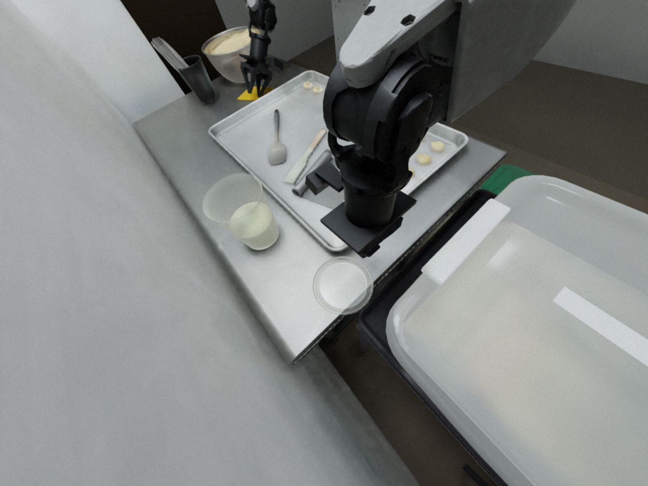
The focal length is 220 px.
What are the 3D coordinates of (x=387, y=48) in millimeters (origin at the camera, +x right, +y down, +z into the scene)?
(35, -107, 118)

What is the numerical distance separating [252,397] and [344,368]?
0.961m

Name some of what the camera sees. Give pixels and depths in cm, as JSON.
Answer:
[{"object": "dark cup", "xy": [205, 91], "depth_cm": 81.3}, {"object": "grey long-handled spatula", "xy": [275, 151], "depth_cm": 63.6}, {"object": "pastry brush", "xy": [291, 173], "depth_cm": 57.6}, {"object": "clear round lid", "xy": [351, 286], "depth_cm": 41.4}, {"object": "plastic piping bag", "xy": [157, 43], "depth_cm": 71.1}]

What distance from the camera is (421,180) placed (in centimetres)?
47.5

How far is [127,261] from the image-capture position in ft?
0.749

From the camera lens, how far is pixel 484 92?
16.6cm

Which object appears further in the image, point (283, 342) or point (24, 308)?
point (283, 342)

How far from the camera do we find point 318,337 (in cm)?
38.6

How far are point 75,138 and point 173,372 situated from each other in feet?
1.305

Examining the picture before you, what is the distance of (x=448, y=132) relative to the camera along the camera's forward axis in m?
0.547

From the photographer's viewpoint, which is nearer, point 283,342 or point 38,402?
point 38,402

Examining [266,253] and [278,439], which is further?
[266,253]

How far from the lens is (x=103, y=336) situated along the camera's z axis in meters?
0.147

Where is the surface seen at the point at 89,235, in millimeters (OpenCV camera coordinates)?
(-224, -7, 206)

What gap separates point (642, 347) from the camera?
0.222m

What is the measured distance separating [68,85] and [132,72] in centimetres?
44.3

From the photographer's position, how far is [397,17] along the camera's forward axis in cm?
11.8

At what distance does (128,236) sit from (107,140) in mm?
357
